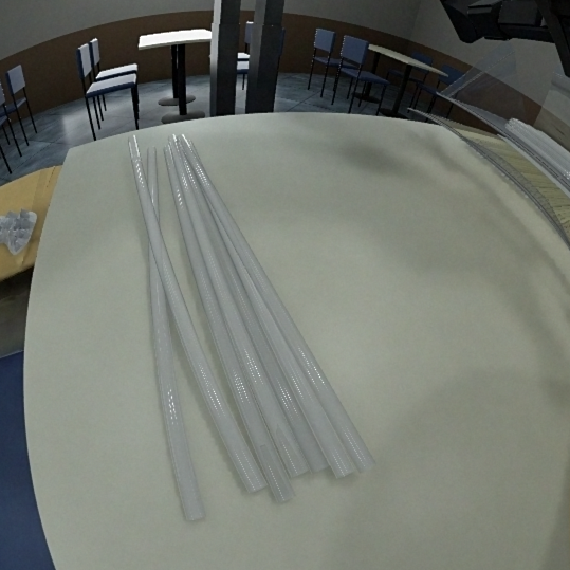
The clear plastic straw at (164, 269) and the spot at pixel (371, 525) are 11.0 cm apart.
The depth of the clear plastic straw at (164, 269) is 10.3 cm.
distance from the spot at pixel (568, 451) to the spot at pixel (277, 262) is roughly 16.8 cm
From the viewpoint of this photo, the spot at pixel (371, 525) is 6.6 cm away.
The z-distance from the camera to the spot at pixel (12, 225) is 48.5 cm.
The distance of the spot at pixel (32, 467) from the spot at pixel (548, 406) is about 21.1 cm.
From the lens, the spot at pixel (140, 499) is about 6.3 cm away.
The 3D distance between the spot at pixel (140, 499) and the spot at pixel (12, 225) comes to 75.5 cm.
